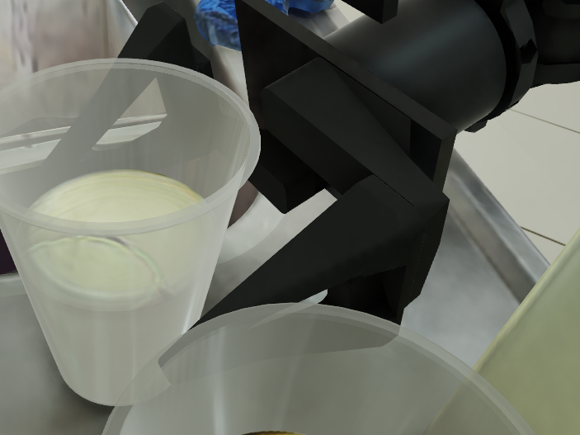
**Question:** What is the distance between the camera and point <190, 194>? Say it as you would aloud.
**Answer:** Two hundred two millimetres

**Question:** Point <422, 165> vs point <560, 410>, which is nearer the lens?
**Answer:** Point <560, 410>

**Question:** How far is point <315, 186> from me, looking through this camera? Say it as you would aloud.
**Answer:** Two hundred forty millimetres

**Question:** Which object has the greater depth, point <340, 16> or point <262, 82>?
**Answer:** Point <340, 16>

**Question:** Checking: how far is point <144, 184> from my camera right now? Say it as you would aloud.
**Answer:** Two hundred one millimetres

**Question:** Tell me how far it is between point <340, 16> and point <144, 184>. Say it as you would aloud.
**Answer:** Three hundred ten millimetres

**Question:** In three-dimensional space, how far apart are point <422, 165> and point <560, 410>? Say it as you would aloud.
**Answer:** Seventy-nine millimetres

